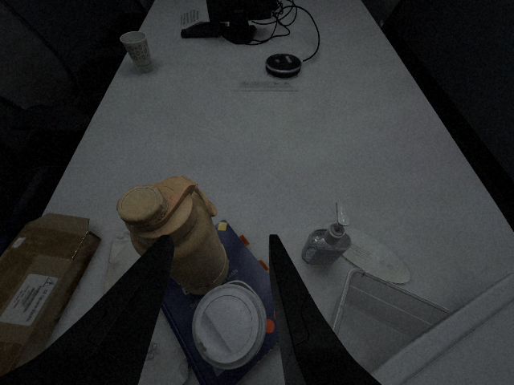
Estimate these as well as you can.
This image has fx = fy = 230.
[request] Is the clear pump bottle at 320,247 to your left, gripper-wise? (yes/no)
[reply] no
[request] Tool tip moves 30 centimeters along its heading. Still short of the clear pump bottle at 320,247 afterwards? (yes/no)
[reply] no
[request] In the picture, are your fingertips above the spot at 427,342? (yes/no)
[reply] Yes.
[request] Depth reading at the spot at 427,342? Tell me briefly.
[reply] Maybe 30.0 centimeters.
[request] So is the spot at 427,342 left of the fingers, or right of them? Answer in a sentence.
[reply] For the spot at 427,342, it's right.
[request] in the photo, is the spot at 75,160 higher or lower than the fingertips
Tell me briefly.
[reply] The spot at 75,160 is higher in the photo.
